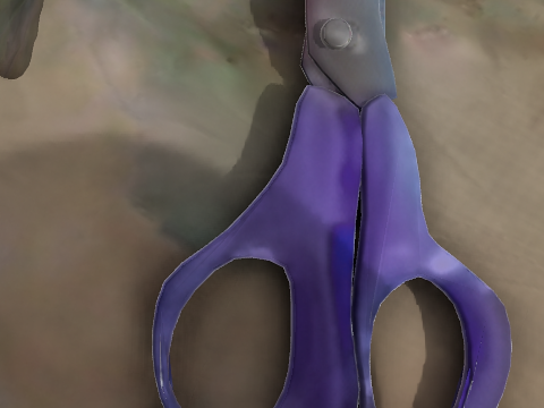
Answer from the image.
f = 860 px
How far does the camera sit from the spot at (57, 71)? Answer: approx. 138 millimetres
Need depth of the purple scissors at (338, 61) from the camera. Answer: approx. 134 millimetres
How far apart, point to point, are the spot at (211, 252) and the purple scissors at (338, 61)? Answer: approx. 36 millimetres
